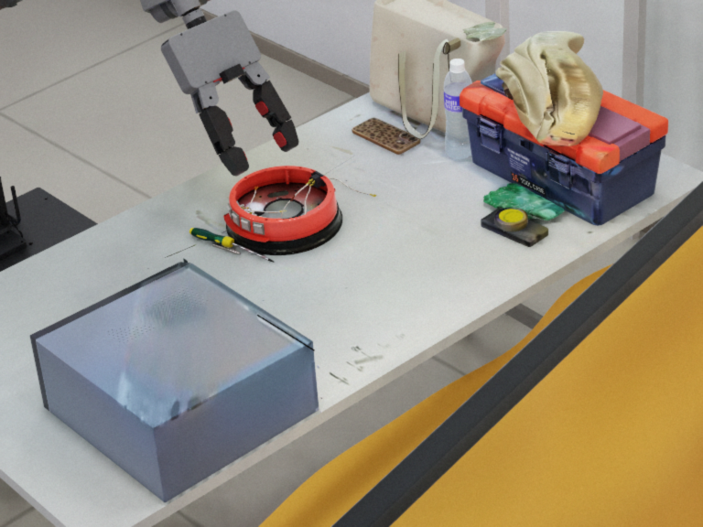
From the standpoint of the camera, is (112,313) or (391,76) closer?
(112,313)

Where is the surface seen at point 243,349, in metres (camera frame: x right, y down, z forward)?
(-0.187, 0.148, 3.216)

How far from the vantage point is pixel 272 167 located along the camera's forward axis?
3.865 metres

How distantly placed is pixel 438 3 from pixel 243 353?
1204 mm

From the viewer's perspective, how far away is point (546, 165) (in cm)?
374.6

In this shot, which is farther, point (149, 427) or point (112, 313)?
point (112, 313)

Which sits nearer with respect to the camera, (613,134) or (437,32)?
(613,134)

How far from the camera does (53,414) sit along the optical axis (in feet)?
10.981

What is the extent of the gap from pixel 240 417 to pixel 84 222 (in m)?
1.450

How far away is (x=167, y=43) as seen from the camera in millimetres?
3648

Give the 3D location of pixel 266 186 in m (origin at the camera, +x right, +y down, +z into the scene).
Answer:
(-0.177, -0.161, 3.887)

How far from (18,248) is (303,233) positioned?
0.984m

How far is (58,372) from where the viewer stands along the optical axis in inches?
127.93

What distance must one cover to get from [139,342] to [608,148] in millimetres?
1024

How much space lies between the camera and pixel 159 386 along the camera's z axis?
3136mm

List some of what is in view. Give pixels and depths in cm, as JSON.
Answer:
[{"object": "green plastic bag", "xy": [530, 200], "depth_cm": 377.9}, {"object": "yellow-topped tape roll", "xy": [512, 220], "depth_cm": 372.3}, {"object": "leopard print phone", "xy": [376, 127], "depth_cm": 409.6}, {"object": "grey case", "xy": [203, 387], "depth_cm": 312.9}]

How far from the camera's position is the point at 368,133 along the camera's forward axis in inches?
160.59

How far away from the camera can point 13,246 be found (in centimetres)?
441.3
